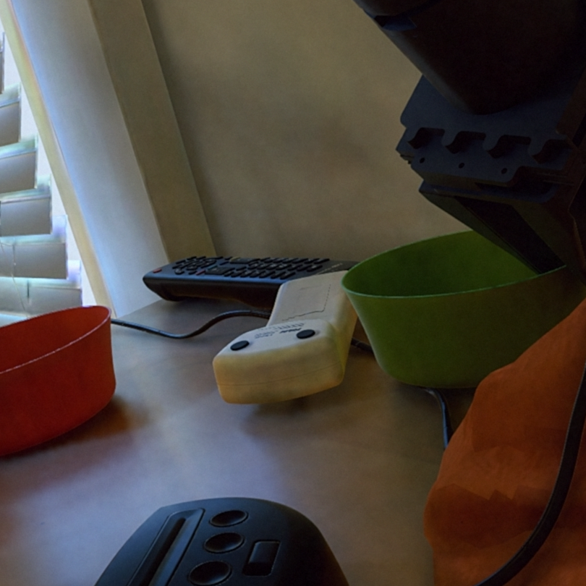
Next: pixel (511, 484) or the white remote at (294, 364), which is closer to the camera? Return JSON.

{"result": "pixel (511, 484)"}

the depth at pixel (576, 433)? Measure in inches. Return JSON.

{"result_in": 10.1}

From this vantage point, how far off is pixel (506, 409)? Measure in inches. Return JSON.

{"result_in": 11.4}

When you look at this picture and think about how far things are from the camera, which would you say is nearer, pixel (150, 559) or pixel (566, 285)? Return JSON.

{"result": "pixel (150, 559)"}

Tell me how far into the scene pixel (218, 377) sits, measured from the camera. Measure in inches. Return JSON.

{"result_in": 18.3}

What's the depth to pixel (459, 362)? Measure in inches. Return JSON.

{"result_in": 16.2}

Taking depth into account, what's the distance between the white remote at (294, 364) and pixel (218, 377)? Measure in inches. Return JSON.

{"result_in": 1.6}

